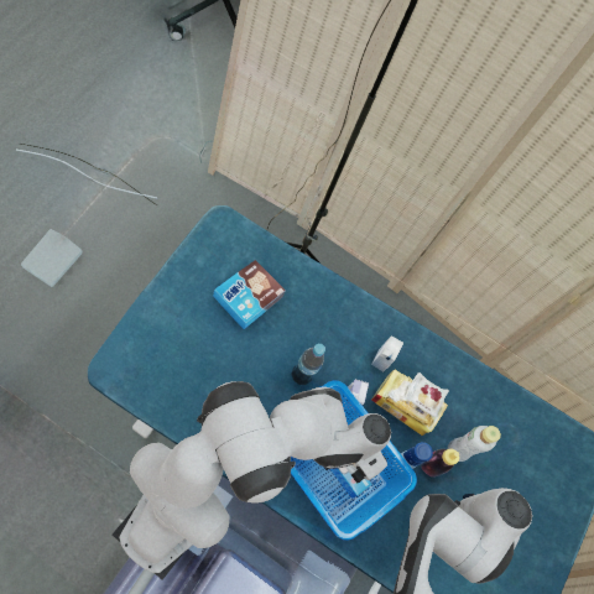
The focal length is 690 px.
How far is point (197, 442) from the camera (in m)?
1.246
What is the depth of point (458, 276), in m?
2.599
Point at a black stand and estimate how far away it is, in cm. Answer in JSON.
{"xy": [322, 209], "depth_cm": 243.5}
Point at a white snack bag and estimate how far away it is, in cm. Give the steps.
Position in the image: (427, 399)
Edges: (410, 384), (442, 404)
Apparent size = sqrt((442 - 410)^2 + (404 - 384)^2) = 38 px
True size: about 9.9 cm
Depth = focal length * true size / apparent size = 690 * 9.9 / 38 = 179.8 cm
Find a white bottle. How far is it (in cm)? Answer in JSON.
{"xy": [473, 443], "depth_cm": 179.5}
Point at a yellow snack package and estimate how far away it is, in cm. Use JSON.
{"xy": [402, 416], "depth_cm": 194.4}
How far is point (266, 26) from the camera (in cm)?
224.5
